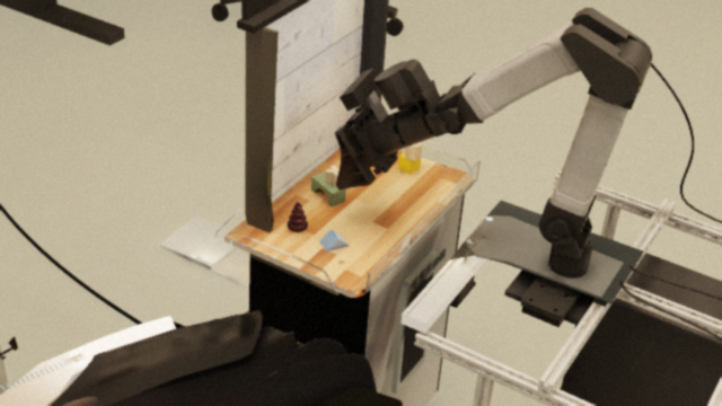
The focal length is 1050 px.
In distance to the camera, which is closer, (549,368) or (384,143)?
(549,368)

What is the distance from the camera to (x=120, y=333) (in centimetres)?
157.0

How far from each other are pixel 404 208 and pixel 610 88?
1.617 feet

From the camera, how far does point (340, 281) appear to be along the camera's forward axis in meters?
1.62

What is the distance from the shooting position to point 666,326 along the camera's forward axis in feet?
5.55

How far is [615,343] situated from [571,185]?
371 millimetres

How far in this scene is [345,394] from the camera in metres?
1.50

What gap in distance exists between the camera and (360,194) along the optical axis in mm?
1816

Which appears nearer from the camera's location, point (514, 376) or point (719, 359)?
point (514, 376)

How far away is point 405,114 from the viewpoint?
5.240 feet

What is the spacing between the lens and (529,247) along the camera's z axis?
65.78 inches

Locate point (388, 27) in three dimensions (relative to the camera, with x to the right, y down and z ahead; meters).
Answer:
(0.092, -0.587, 3.519)

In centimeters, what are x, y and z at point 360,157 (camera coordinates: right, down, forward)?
(-0.1, -7.1, 164.6)

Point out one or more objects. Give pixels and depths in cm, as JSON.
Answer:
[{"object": "dark red tiered tree", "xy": [297, 214], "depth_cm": 170.1}, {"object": "blue-grey triangular block", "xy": [331, 238], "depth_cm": 168.6}, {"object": "green arch block", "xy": [334, 199], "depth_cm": 177.2}]

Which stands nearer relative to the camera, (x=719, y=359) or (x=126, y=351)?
(x=126, y=351)

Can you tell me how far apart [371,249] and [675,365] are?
533 mm

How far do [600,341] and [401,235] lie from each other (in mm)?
388

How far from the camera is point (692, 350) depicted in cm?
168.7
